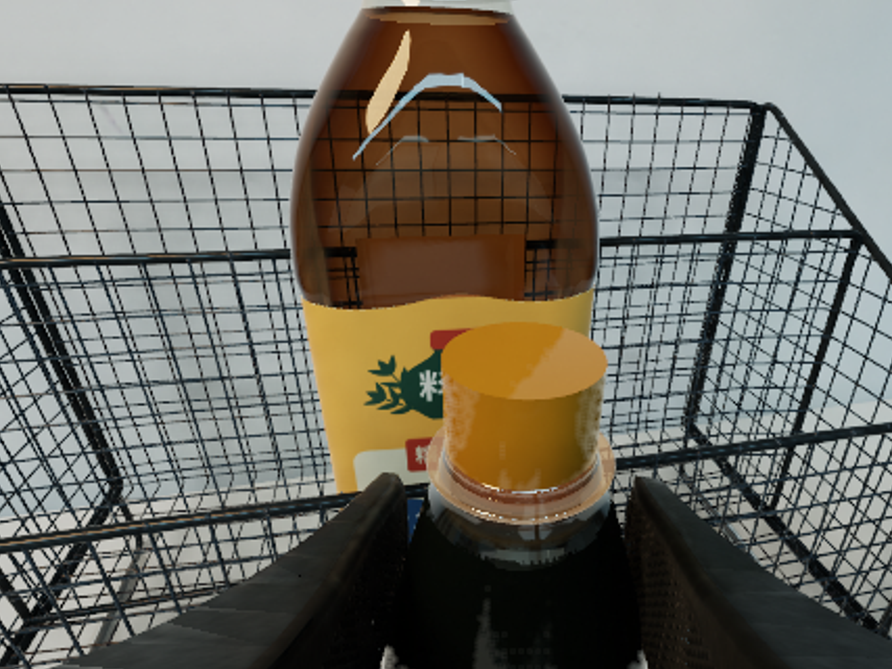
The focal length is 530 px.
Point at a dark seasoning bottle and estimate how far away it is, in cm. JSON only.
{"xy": [542, 567], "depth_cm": 8.0}
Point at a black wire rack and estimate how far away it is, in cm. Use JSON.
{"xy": [101, 532], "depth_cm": 12.2}
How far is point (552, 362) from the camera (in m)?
0.079
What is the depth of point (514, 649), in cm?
8.3
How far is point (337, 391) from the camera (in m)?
0.131
